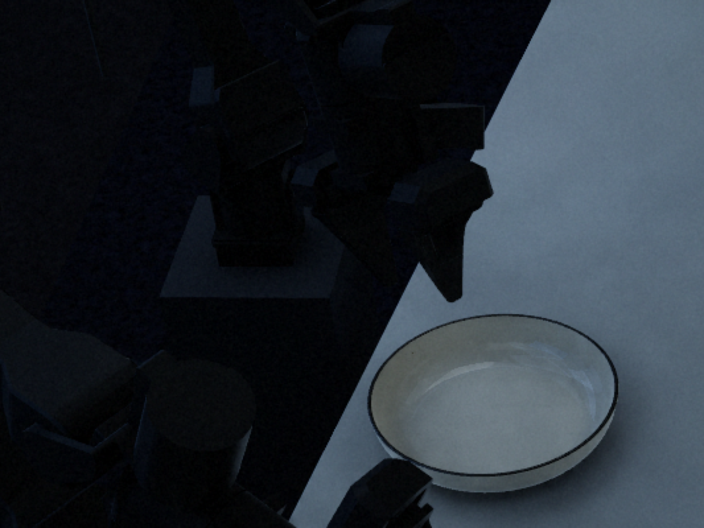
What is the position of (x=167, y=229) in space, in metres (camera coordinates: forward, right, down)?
(3.217, -0.261, -0.049)

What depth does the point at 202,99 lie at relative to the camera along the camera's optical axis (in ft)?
5.750

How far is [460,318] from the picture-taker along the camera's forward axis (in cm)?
175.1

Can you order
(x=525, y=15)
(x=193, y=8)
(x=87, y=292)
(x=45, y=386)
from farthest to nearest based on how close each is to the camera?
(x=525, y=15) → (x=87, y=292) → (x=193, y=8) → (x=45, y=386)

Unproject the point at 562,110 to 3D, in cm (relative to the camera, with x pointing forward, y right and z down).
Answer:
(196.7, 18.1, -13.3)

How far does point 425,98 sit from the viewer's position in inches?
59.53

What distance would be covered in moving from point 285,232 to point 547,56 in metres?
0.351

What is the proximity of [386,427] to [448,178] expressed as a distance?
20.3 cm

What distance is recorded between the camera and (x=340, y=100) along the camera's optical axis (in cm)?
157.8

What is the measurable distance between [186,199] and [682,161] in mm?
1478

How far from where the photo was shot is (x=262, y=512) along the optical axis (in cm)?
123.1

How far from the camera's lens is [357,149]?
158.8 centimetres

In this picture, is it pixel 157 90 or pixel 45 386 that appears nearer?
pixel 45 386

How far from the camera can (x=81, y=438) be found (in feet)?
4.059

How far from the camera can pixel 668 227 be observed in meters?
1.811

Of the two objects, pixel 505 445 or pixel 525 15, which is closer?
pixel 505 445

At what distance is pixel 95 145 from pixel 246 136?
1.701 metres

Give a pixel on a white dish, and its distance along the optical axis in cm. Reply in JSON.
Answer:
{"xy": [437, 413], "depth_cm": 165.4}
